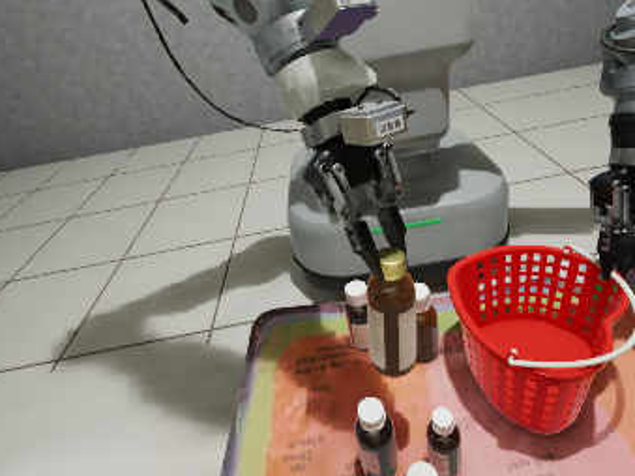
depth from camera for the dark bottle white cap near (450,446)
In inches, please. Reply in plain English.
The distance from the camera to the dark bottle white cap near (450,446) is 16.8 inches.

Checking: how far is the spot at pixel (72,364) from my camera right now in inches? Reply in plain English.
The camera is separated from the spot at pixel (72,364) by 42.7 inches.

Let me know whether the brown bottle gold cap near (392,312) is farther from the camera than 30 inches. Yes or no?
no

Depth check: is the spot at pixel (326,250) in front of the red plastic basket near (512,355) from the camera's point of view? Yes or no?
no

